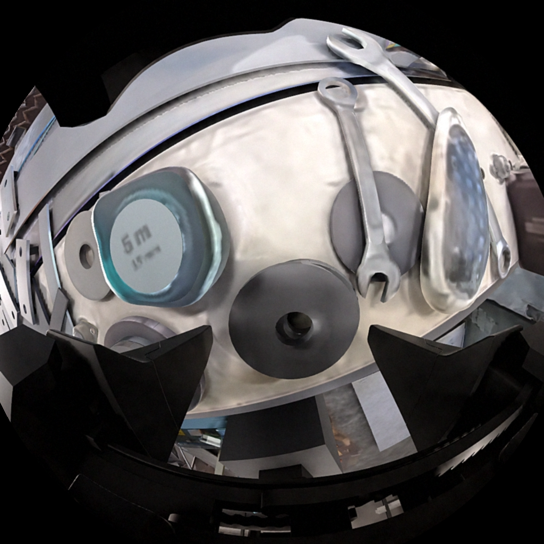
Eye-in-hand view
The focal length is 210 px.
Query: How far apart, point to point, are the spot at pixel 353,251 and the teal tape measure at 169,215?
A. 22.5 centimetres B. 10.3 centimetres
Result: B.
Query: The spot at pixel 399,363 further away than the grey metal ring at 267,285?
A. No B. Yes
Result: A.
Query: Let me know the depth of the teal tape measure at 169,215.
A. 16.8 centimetres B. 8.4 centimetres C. 11.9 centimetres D. 5.9 centimetres
Result: B.
Query: Compute the depth of the small silver wrench at 359,154 in camera coordinates.
A. 10.3 centimetres B. 16.5 centimetres C. 26.4 centimetres D. 6.4 centimetres
Result: A.
Query: What distance separates the grey metal ring at 267,285 from the small silver wrench at 359,154?
A. 9.5 centimetres B. 4.4 centimetres C. 2.0 centimetres D. 1.0 centimetres
Result: A.
Query: the spot at pixel 353,251 further from lens than the spot at pixel 134,265
A. No B. Yes
Result: B.
Query: Tell me the distance from the viewpoint to the large silver wrench at 417,101.
A. 2.4 centimetres B. 1.2 centimetres C. 4.7 centimetres D. 9.3 centimetres
Result: D.
Query: Tell me the distance from the viewpoint to the spot at pixel 197,49.
A. 24.2 centimetres B. 15.1 centimetres C. 5.9 centimetres D. 9.4 centimetres
Result: D.
